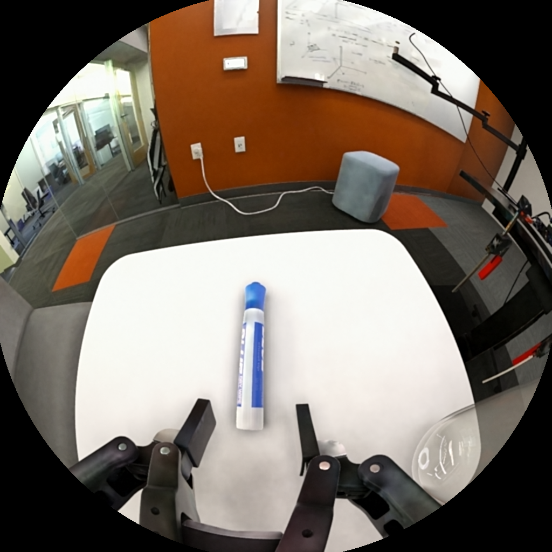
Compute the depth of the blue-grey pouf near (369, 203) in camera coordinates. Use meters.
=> 1.161 m
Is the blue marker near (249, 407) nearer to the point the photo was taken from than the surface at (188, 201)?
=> yes
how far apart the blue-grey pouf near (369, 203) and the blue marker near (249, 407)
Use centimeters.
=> 136.8 cm
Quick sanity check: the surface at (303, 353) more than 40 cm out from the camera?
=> no
